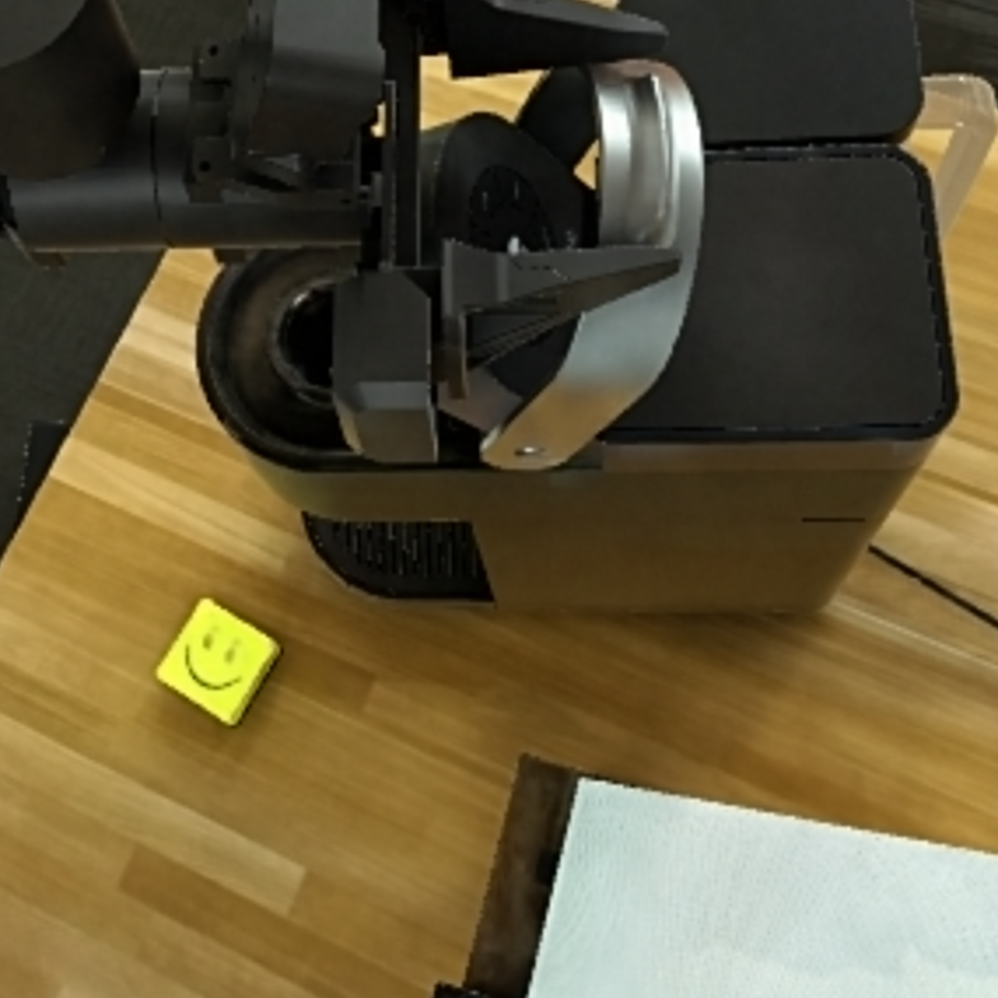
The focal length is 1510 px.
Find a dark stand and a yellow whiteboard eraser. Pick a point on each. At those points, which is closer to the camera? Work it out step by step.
Dark stand: at (520, 863), depth ≈ 60.8 cm
Yellow whiteboard eraser: at (218, 649), depth ≈ 84.0 cm
Comparison: 60.8 < 84.0
Closer to the camera: dark stand
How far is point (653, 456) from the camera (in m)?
0.567
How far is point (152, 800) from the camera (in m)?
0.835
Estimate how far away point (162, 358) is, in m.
0.938
